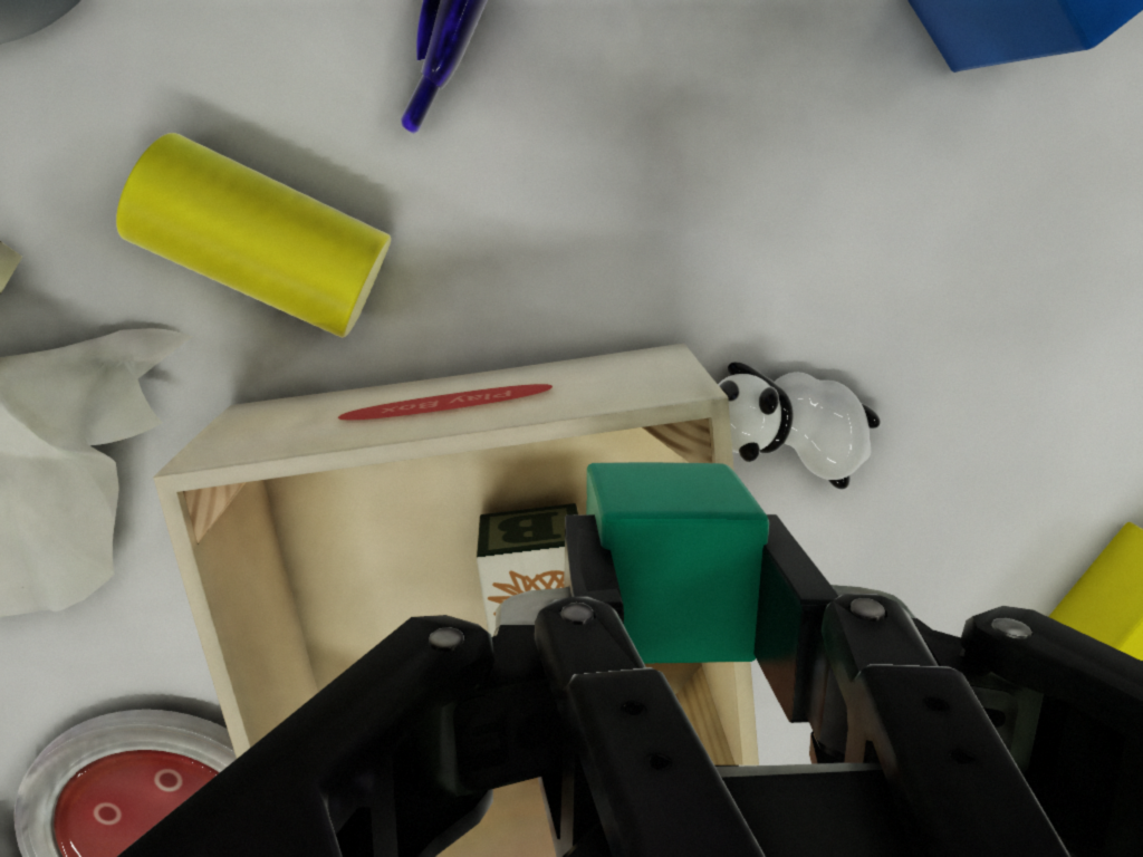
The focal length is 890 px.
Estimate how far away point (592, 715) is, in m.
0.094
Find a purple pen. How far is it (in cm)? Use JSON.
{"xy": [448, 36], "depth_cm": 22.1}
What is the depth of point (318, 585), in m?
0.277
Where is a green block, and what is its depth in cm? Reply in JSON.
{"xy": [685, 595], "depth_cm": 15.7}
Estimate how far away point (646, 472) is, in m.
0.173
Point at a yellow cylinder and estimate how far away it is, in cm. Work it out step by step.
Position in the image: (300, 259)
Edges: (128, 176), (371, 286)
Apparent size = sqrt((371 - 128)^2 + (286 - 176)^2) = 267 px
True size: about 6.2 cm
Depth = focal length * true size / apparent size = 890 * 6.2 / 267 = 20.7 cm
